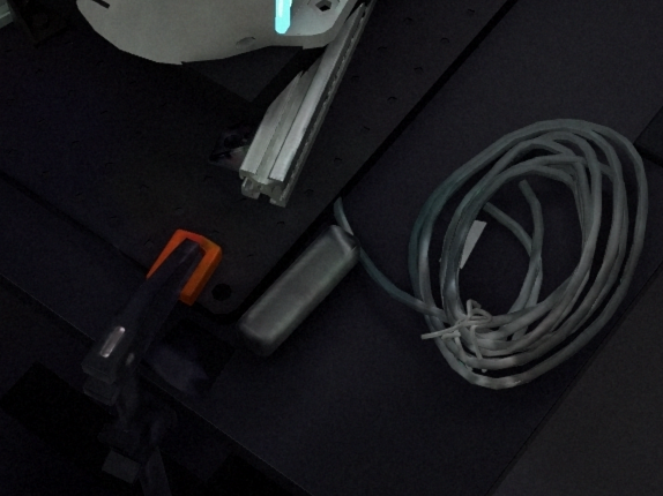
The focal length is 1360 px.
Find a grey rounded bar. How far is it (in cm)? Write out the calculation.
Location: (263, 327)
Edge pixels: (246, 346), (352, 235)
Span in the image = sqrt((352 - 246)^2 + (346 - 235)^2) = 153 px
True span ≈ 8.2 cm
Depth = focal length * true span / span in the image = 1360 * 8.2 / 153 = 72.9 cm
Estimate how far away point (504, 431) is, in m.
0.683
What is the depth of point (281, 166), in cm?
71.8
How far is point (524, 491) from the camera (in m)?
1.474
